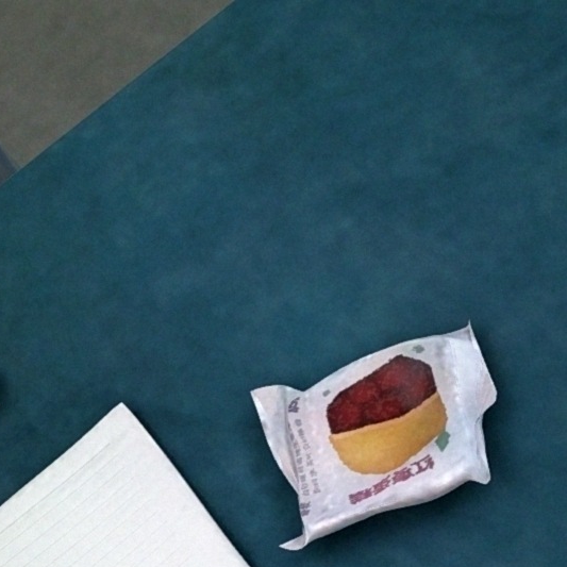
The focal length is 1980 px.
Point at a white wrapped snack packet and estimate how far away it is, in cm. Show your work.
Location: (416, 446)
Endpoints: (280, 468), (495, 399)
Size in pixels = √((495 − 280)² + (468 − 399)²) = 226 px
Real size ≈ 10.3 cm
Depth = focal length × real size / size in pixels = 1980 × 10.3 / 226 = 90.2 cm
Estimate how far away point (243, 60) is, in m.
1.046
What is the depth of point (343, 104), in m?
1.006
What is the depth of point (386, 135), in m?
0.985
